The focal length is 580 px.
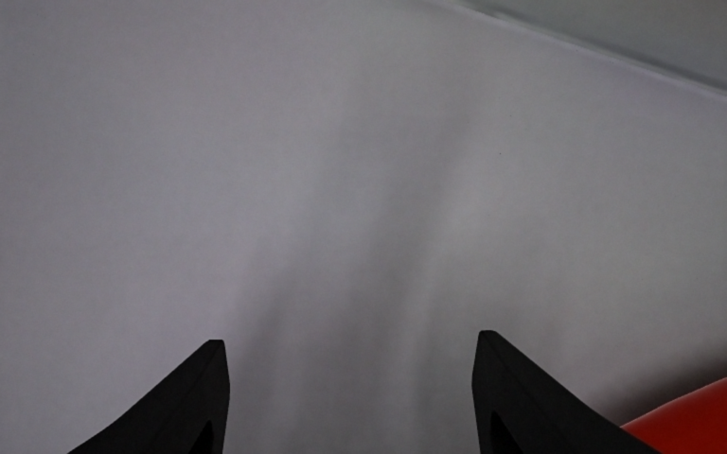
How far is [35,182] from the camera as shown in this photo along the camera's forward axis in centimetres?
20.6

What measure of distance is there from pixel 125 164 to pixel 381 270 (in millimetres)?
99

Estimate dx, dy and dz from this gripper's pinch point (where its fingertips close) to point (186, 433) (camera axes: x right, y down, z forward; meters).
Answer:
(-0.024, 0.005, -0.027)

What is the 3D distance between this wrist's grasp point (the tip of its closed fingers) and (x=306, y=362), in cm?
8.6

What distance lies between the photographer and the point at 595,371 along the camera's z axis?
200 mm

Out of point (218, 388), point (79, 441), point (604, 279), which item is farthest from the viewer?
point (604, 279)

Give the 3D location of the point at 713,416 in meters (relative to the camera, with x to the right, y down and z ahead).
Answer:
(0.097, 0.053, 0.162)

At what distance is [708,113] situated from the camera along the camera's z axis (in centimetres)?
22.6

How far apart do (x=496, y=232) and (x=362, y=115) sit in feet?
0.215

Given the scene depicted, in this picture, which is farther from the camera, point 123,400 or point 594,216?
point 594,216

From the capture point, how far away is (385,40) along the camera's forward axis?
0.227 meters

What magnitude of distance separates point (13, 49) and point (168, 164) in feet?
0.245

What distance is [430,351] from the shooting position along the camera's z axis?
0.198 m

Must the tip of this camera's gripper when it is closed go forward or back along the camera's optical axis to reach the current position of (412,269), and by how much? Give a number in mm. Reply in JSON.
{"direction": "forward", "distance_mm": 92}

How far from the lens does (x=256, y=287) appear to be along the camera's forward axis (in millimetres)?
201

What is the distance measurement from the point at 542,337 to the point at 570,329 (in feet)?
0.034

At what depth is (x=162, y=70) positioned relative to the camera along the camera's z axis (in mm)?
219

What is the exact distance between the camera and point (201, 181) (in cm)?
20.9

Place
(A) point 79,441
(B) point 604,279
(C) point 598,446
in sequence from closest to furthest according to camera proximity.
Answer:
(C) point 598,446 < (A) point 79,441 < (B) point 604,279

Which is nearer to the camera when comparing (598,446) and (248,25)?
(598,446)

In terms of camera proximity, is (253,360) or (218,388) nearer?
(218,388)

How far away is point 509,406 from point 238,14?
189mm

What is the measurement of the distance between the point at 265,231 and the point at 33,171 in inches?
3.34

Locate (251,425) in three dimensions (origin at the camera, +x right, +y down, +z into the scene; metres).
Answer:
(-0.036, 0.064, 0.189)

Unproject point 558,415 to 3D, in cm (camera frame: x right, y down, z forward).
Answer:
(2.5, 2.4, 7.6)

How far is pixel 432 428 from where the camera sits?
0.630ft

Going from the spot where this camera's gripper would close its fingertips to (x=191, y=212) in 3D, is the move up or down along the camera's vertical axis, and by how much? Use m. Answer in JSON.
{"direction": "up", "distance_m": 0.031}
